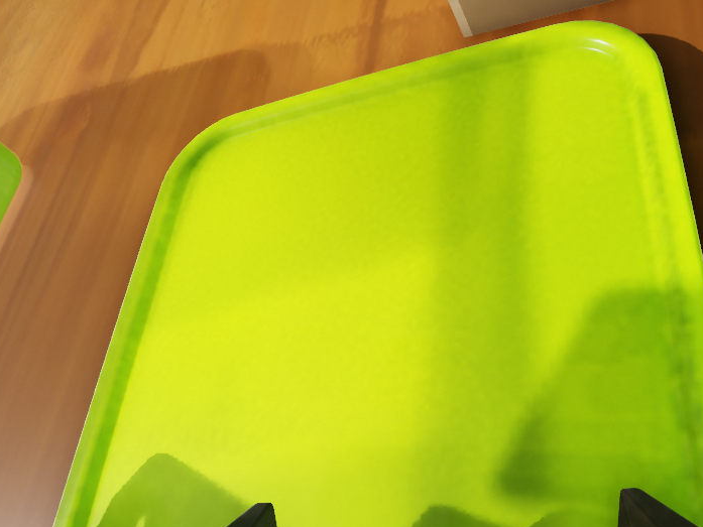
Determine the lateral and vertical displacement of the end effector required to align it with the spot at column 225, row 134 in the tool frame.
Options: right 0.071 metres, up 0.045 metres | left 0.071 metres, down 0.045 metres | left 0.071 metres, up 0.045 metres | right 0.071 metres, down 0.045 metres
left 0.071 metres, up 0.045 metres
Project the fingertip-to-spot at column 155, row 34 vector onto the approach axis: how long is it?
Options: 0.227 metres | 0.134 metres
0.227 metres
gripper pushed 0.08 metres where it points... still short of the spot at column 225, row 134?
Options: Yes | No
Yes
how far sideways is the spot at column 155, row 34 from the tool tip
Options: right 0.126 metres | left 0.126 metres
left 0.126 metres
